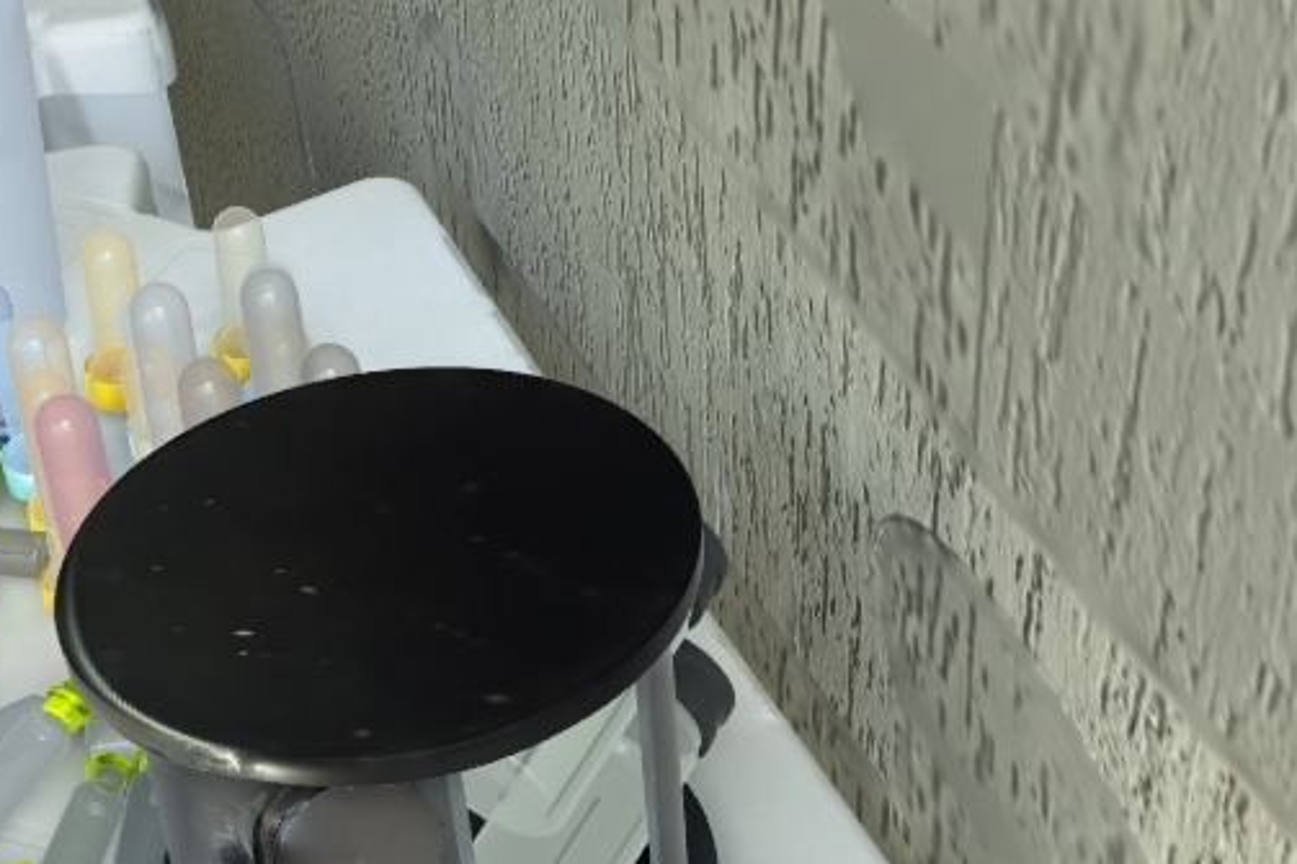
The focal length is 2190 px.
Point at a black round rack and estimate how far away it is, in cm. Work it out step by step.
Location: (339, 586)
Endpoints: (147, 762), (677, 737)
Apparent size = sqrt((677 - 147)^2 + (762 - 737)^2) = 531 px
True size: about 15.1 cm
Distance from the camera = focal length * true size / apparent size = 2190 * 15.1 / 531 = 62.3 cm
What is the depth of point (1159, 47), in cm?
49.6
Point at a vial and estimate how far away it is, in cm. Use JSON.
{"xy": [14, 762], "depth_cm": 74.0}
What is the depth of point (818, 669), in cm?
83.7
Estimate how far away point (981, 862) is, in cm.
73.6
